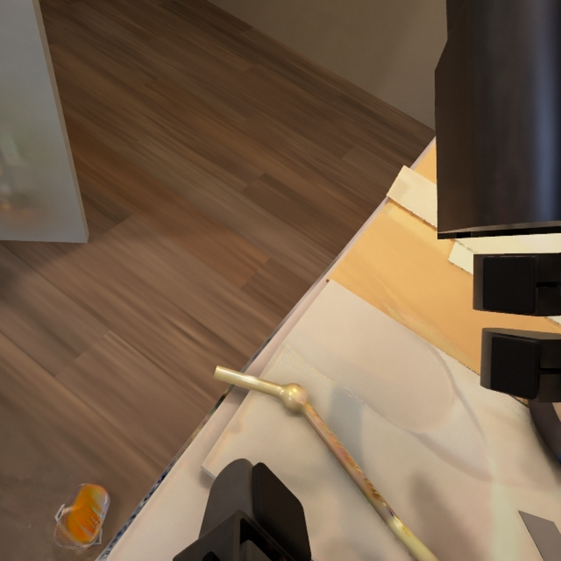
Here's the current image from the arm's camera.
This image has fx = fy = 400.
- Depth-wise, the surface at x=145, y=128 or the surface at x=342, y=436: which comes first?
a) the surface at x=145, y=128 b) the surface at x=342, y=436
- b) the surface at x=342, y=436
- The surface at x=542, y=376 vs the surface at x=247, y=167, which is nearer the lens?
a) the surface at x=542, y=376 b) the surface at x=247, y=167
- a) the surface at x=542, y=376
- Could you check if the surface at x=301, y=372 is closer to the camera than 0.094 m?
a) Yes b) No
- b) No
